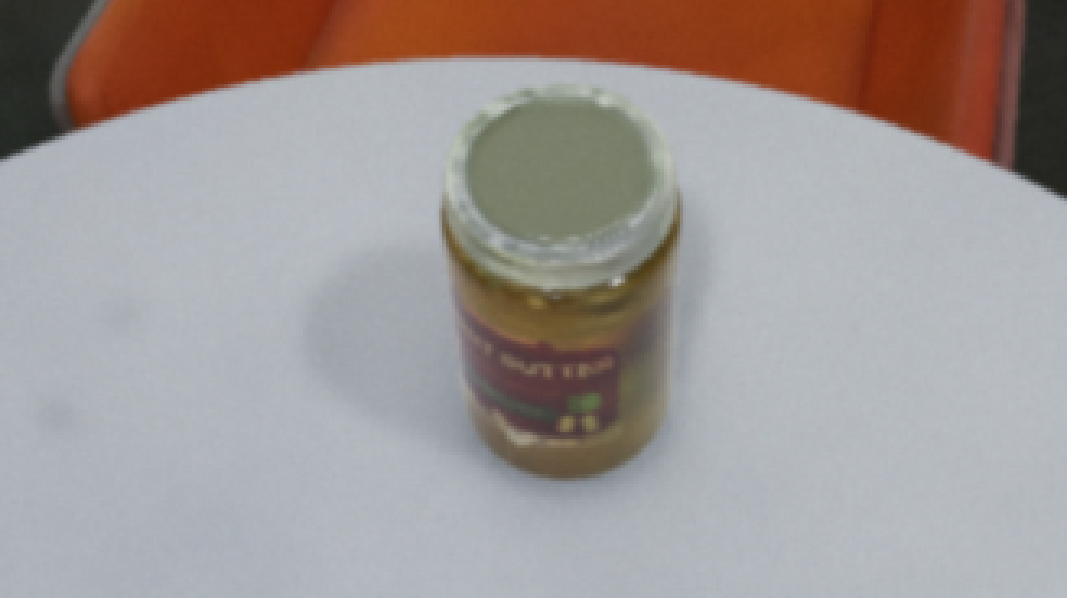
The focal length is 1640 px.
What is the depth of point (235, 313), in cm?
73.7
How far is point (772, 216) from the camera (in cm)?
75.6
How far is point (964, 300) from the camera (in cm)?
72.0
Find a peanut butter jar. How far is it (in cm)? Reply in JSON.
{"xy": [609, 359], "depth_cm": 60.2}
